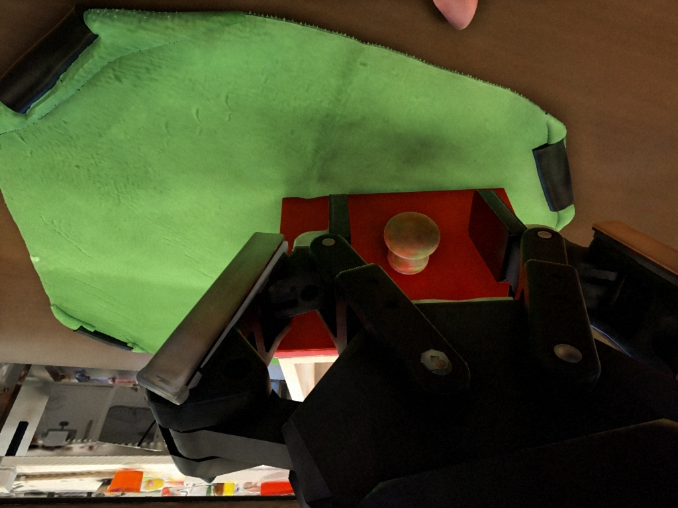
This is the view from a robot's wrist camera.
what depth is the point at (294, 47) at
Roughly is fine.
Looks like 15 centimetres.
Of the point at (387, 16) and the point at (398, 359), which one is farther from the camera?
The point at (387, 16) is deeper.
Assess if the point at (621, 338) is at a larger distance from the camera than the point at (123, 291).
no
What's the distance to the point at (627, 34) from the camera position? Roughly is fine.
Estimated at 15 centimetres.
